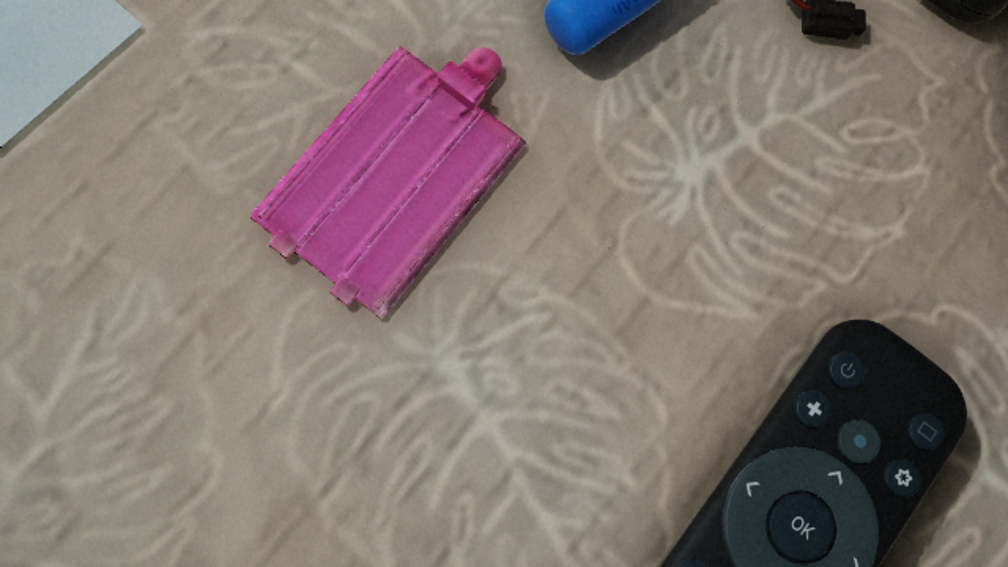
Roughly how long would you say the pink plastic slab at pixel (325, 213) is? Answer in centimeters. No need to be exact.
About 7 cm

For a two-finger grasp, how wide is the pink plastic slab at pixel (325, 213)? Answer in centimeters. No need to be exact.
About 4 cm

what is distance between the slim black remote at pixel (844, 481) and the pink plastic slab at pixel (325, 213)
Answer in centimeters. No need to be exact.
About 13 cm

